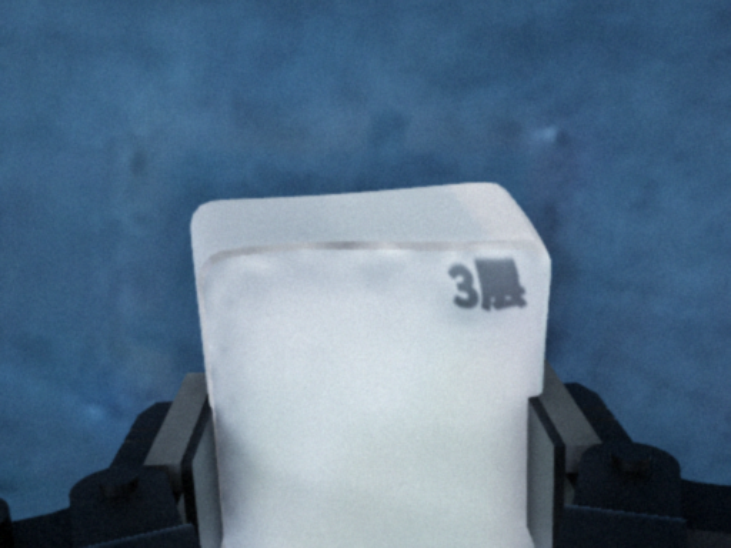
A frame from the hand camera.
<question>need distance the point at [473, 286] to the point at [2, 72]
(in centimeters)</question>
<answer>10.5 centimetres.</answer>
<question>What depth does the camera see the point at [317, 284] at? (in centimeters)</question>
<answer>12.9 centimetres.</answer>
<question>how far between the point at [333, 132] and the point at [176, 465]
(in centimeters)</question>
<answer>8.3 centimetres.</answer>
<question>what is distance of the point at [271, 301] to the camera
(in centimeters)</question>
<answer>12.9 centimetres.</answer>
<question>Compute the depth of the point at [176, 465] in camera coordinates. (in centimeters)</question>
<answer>11.8 centimetres.</answer>
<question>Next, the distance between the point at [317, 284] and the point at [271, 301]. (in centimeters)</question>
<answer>0.7 centimetres.</answer>
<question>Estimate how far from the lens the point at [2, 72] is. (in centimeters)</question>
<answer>17.2 centimetres.</answer>
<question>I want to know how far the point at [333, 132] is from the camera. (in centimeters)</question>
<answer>17.7 centimetres.</answer>
